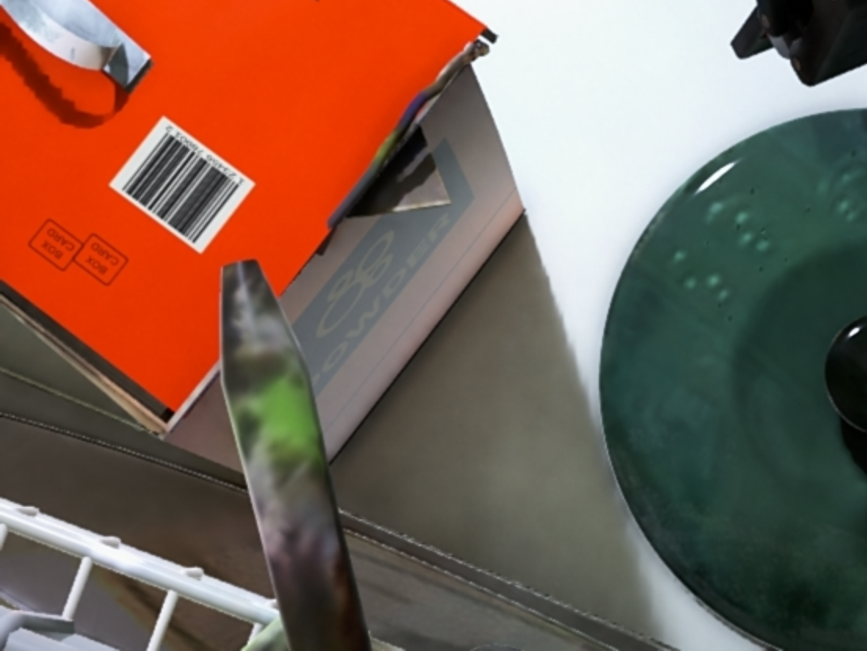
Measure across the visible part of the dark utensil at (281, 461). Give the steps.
Actual span: about 2.3 cm
Opposite edges: (243, 470), (326, 451)
Span in pixels = sqrt((326 - 243)^2 + (470 - 451)^2) = 85 px
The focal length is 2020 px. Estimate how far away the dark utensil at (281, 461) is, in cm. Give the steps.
Distance from the camera = focal length * actual span / span in pixels = 2020 * 2.3 / 85 = 54.7 cm
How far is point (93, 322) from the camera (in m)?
0.650
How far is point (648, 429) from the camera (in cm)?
88.5
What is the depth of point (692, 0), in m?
0.936
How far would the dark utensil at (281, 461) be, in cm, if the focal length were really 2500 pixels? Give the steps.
Distance from the camera = focal length * actual span / span in pixels = 2500 * 2.3 / 85 = 67.6 cm
